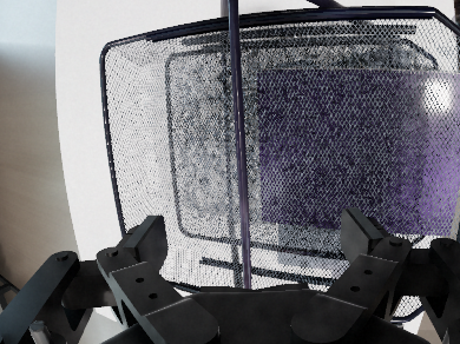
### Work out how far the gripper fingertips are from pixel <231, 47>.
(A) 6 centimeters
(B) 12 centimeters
B

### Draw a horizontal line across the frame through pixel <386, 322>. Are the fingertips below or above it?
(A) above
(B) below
A

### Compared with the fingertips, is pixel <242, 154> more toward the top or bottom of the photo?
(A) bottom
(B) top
B

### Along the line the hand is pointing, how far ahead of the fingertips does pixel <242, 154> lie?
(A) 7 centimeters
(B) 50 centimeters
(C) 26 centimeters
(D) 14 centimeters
A

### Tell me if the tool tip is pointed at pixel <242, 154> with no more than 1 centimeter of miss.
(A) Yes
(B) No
B

